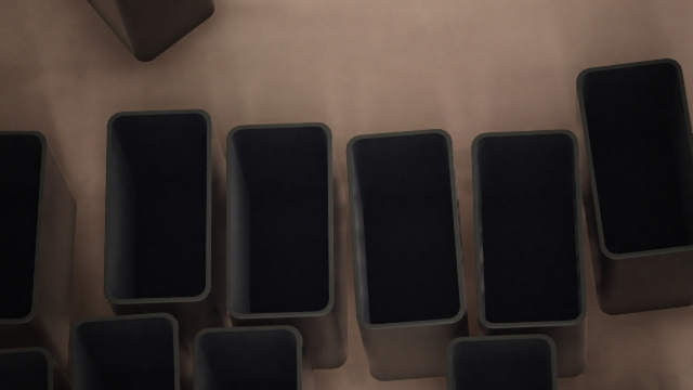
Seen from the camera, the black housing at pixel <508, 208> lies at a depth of 0.777 m.
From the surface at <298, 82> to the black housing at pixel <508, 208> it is 0.073 m.
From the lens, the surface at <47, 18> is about 0.811 m away.
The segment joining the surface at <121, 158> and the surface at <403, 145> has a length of 0.079 m.
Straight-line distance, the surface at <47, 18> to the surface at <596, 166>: 0.168 m.
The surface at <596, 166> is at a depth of 0.779 m.
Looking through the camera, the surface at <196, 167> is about 0.781 m away.
